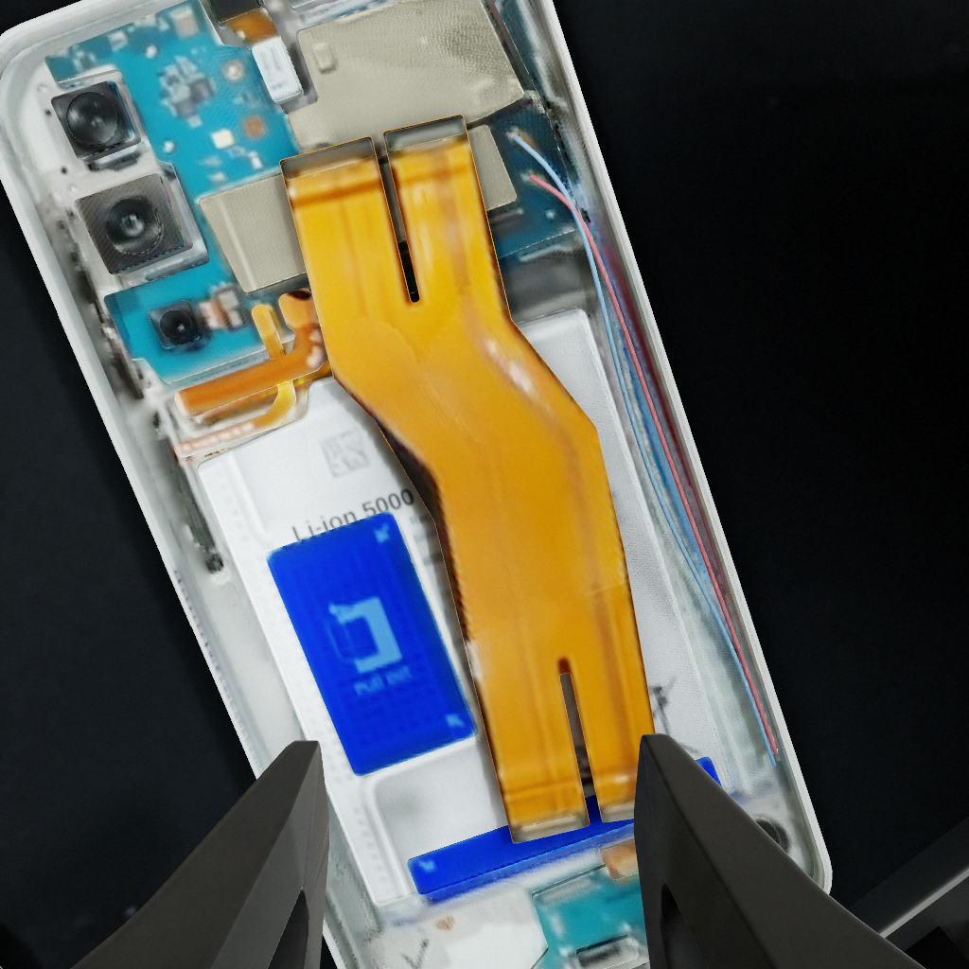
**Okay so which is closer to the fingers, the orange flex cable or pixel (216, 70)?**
orange flex cable

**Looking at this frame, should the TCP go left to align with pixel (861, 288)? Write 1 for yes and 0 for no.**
0

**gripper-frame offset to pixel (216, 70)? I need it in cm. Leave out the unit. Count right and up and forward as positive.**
(-3.4, 6.6, 6.4)

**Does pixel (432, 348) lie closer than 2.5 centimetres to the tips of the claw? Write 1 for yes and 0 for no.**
0

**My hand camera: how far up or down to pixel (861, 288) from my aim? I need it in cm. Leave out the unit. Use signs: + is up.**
3.5

